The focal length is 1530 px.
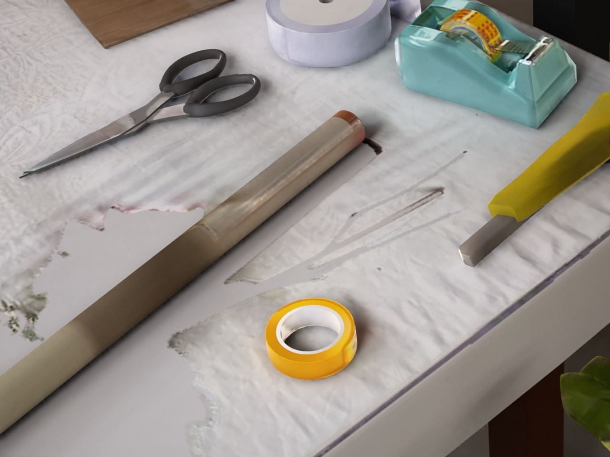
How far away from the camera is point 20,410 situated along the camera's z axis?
78.7cm

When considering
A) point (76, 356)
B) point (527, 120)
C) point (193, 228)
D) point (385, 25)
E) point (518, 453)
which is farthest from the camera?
point (518, 453)

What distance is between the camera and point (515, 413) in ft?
3.498

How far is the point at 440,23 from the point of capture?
0.982 m

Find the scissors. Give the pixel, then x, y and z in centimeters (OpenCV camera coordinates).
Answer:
(176, 90), at (-8.4, -9.0, 99.6)

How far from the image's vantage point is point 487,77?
937 millimetres

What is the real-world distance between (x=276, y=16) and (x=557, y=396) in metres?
0.330

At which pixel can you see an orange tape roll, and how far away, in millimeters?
[305,366], 792 millimeters

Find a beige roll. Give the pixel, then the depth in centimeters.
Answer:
(49,366), 79.7 centimeters

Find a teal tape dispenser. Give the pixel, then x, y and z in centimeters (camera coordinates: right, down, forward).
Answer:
[438, 51], at (8.3, -11.0, 94.7)

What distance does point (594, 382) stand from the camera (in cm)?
80.7

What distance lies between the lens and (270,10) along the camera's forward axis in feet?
3.347

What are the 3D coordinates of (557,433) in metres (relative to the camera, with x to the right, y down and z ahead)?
(0.181, 0.148, 1.099)

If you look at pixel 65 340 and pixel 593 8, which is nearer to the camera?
pixel 65 340

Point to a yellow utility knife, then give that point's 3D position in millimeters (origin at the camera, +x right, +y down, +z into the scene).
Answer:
(565, 161), at (150, -39, 878)

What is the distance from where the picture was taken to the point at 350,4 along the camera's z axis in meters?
1.016

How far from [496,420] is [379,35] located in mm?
290

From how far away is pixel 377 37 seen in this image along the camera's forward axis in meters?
1.012

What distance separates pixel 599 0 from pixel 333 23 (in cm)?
26.4

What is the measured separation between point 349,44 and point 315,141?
0.112m

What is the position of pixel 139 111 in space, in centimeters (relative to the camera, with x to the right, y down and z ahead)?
(-10.6, -7.6, 98.5)

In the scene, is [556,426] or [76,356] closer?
[76,356]
